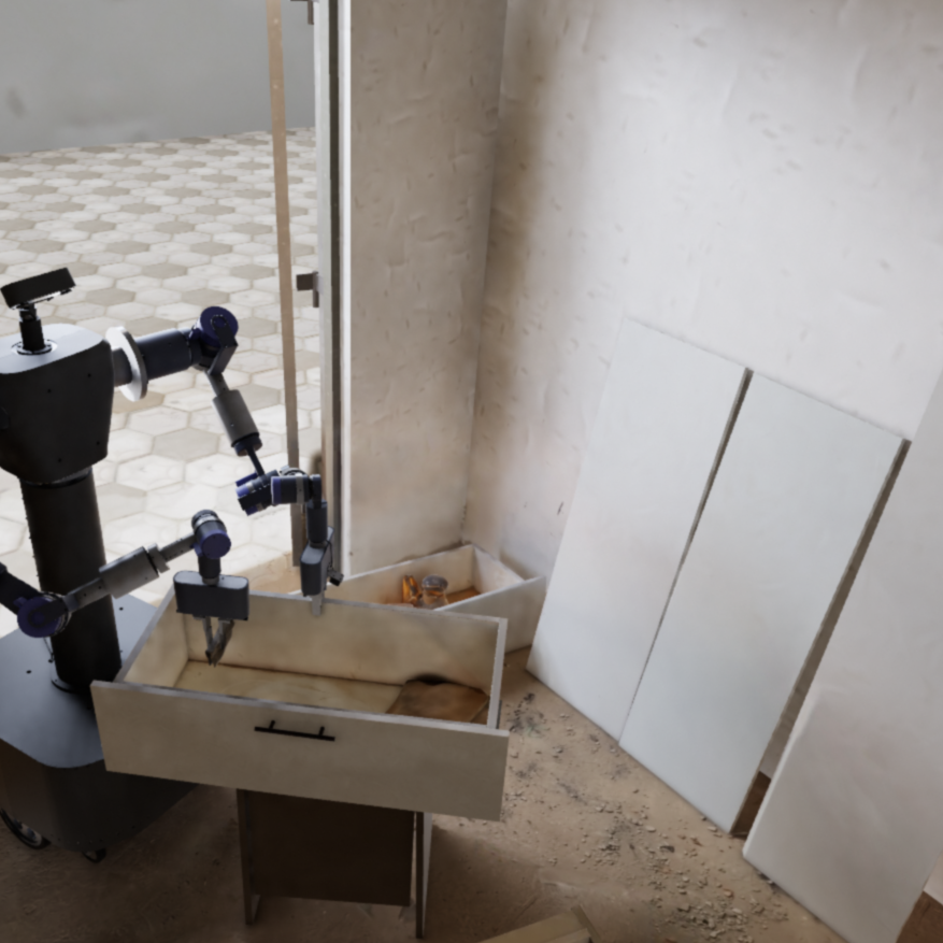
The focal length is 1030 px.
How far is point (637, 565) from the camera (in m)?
2.95
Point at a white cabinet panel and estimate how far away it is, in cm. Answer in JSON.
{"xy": [625, 495], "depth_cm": 295.1}
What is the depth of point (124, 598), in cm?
290.2
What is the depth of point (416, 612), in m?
2.30
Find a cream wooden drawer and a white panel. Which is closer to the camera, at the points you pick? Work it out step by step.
Cream wooden drawer: pixel (238, 722), depth ~ 203.9 cm
White panel: pixel (779, 595), depth ~ 260.2 cm
Depths: 203.9 < 260.2
Answer: cream wooden drawer
